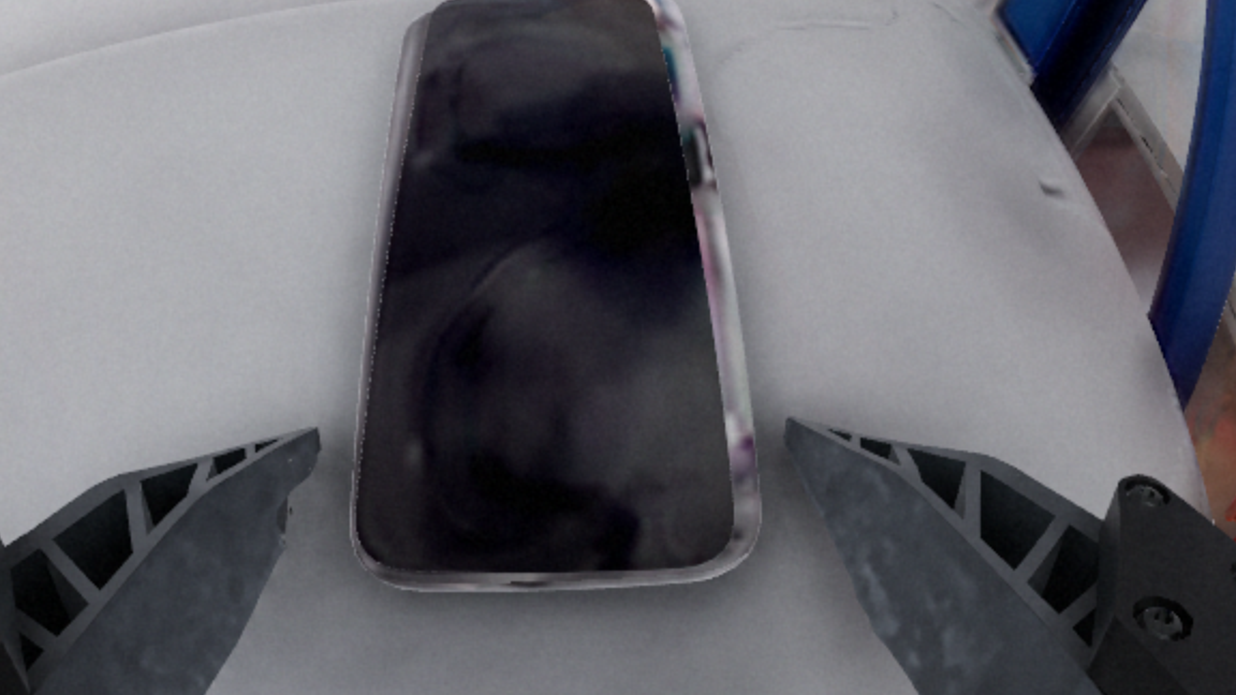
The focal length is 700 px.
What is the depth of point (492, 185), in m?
0.14
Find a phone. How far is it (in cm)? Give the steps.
Position in the image: (601, 230)
Endpoints: (369, 291), (735, 291)
Size in pixels = 735 - 369 = 366 px
Physical size ≈ 7.0 cm
Depth = focal length * physical size / size in pixels = 700 * 7.0 / 366 = 13.4 cm
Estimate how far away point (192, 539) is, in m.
0.07
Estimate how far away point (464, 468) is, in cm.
11.3
